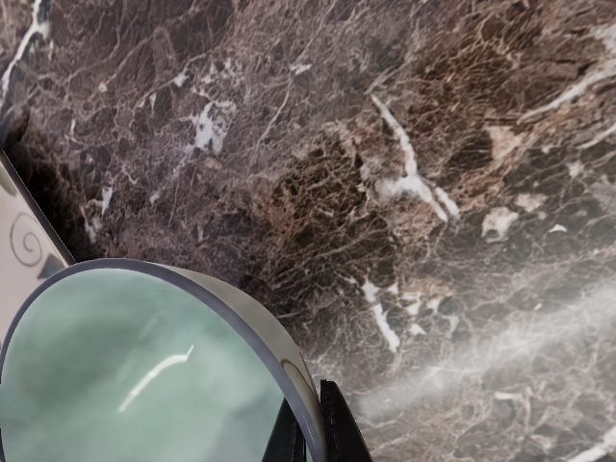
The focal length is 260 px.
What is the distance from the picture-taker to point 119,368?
118 mm

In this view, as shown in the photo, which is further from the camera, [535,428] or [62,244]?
[62,244]

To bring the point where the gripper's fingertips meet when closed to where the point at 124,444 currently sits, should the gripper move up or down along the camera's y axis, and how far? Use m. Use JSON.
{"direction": "down", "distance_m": 0.035}

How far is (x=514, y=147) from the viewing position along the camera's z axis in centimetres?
11.6

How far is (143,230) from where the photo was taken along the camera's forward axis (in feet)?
0.577

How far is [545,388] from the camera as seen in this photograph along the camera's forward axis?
121 millimetres

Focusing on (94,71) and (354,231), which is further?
(94,71)

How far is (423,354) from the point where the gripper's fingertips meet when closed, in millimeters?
72

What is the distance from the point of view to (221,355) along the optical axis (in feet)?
0.423

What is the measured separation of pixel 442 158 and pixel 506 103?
0.033 meters

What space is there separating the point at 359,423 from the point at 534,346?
0.096 metres

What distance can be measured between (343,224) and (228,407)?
0.105 meters

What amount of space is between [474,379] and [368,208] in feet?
0.323

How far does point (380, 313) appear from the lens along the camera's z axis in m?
0.138

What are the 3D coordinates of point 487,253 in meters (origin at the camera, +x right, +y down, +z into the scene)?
(0.083, 0.010, 0.122)

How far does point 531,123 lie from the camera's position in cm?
11.3

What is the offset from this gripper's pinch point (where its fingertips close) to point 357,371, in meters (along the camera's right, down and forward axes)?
(0.026, 0.019, 0.054)

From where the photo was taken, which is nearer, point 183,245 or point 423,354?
point 423,354

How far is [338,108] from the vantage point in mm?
134

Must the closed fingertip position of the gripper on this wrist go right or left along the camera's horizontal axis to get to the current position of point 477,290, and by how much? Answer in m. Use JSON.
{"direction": "right", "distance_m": 0.079}

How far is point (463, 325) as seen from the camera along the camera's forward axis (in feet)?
0.420

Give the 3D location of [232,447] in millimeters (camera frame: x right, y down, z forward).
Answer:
(-34, 97, 118)

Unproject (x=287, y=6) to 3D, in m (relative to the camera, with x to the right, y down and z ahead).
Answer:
(-0.011, -0.116, 0.136)

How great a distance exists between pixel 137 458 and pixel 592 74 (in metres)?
0.248

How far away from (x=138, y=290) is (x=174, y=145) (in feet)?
0.324
